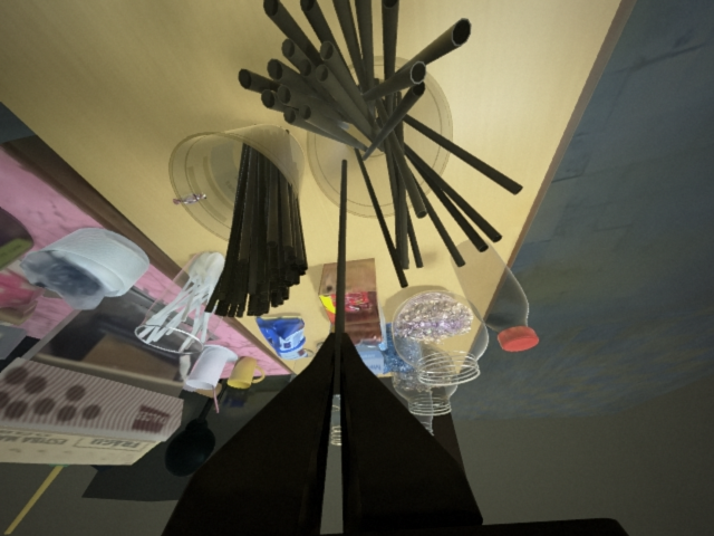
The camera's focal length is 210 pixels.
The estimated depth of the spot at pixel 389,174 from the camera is 0.19 metres.
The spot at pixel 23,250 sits 0.36 metres from the camera.
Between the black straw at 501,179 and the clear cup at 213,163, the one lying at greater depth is the clear cup.
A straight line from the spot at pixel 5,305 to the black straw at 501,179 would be 0.93 metres long.
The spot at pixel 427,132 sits 0.16 metres from the camera.
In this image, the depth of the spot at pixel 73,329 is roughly 0.38 metres.
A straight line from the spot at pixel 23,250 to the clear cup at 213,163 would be 0.46 metres long.
